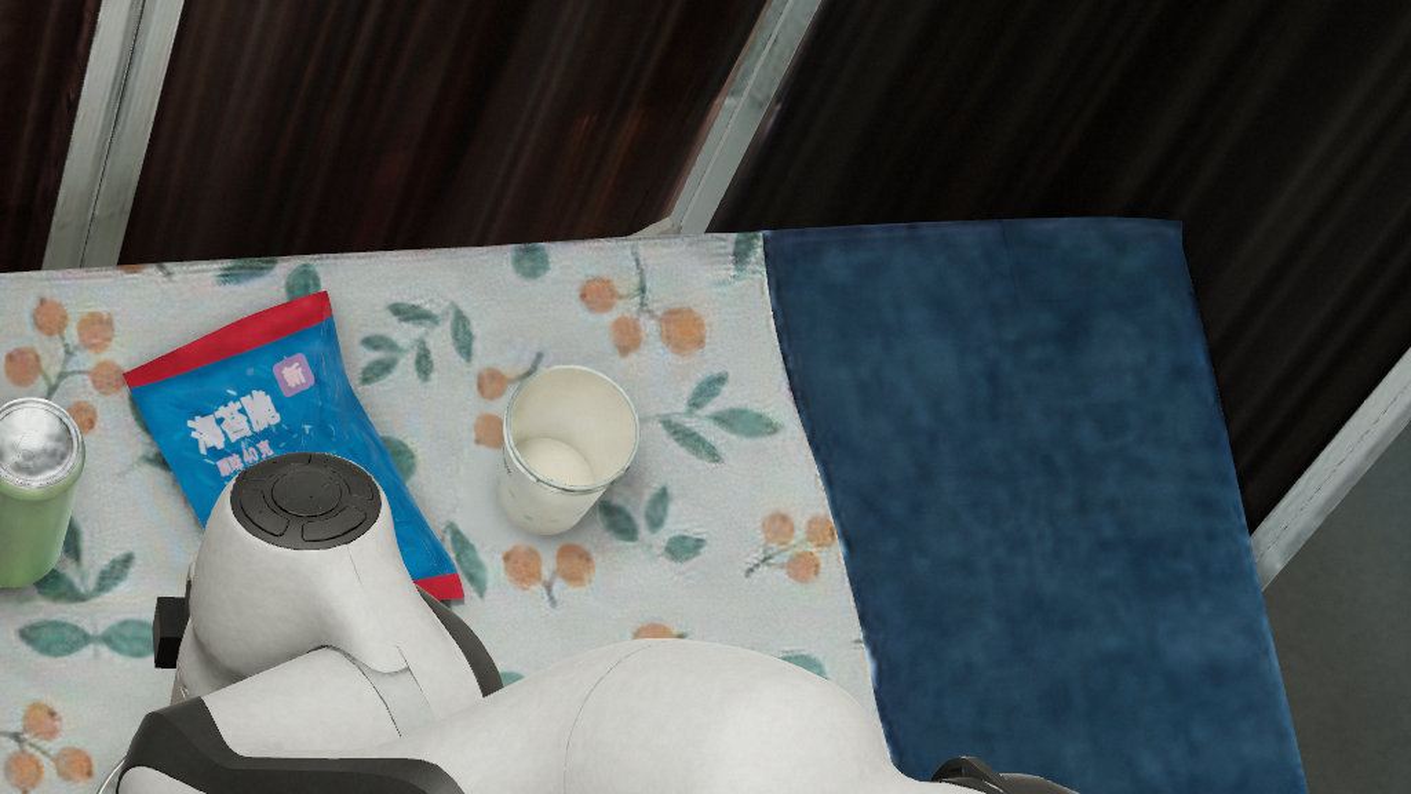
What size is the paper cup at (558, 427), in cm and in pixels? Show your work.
Actual size ~ 7.2 cm
Endpoints: (506, 427), (639, 427)
Size in pixels = 639 - 506 = 133 px
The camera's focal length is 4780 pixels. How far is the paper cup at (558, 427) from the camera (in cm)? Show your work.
Distance = focal length * actual size / size in pixels = 4780 * 7.2 / 133 = 258.8 cm
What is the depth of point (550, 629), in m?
2.565
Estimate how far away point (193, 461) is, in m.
2.535
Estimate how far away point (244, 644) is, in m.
2.193
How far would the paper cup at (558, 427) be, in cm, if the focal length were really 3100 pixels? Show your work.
Distance = focal length * actual size / size in pixels = 3100 * 7.2 / 133 = 167.8 cm
